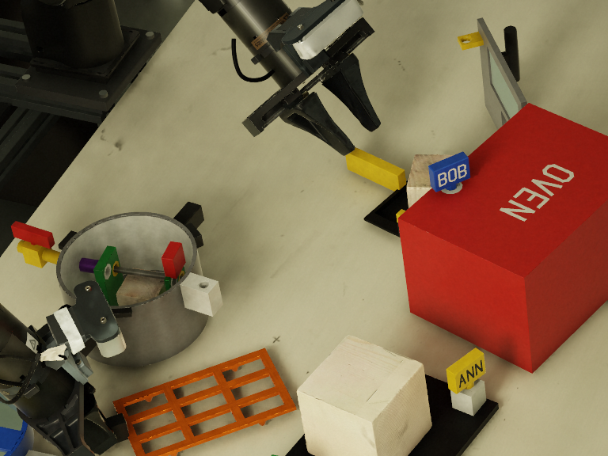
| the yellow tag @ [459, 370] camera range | 2.02 m |
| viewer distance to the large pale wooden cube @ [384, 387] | 1.98 m |
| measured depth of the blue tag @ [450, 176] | 2.10 m |
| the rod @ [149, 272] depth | 2.18 m |
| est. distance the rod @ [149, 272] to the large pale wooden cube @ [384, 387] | 0.30 m |
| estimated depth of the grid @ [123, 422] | 2.07 m |
